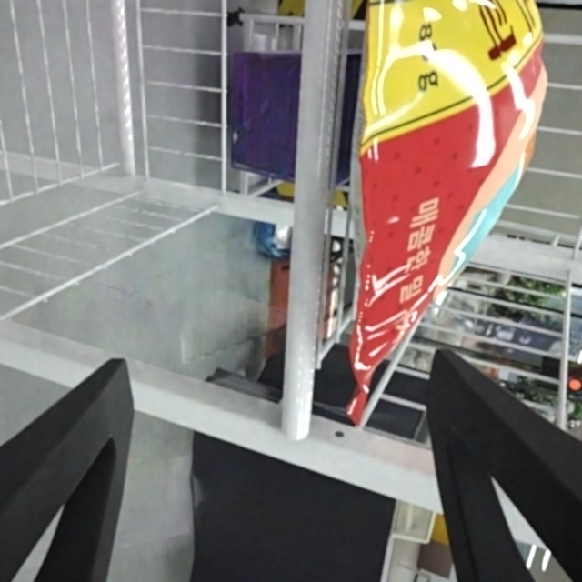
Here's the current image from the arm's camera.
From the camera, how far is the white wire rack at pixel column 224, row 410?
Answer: About 9.2in
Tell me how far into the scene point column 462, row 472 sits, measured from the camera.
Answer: About 4.0in
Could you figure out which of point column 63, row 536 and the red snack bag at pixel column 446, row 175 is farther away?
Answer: The red snack bag at pixel column 446, row 175
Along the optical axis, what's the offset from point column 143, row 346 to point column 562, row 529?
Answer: About -63.2in
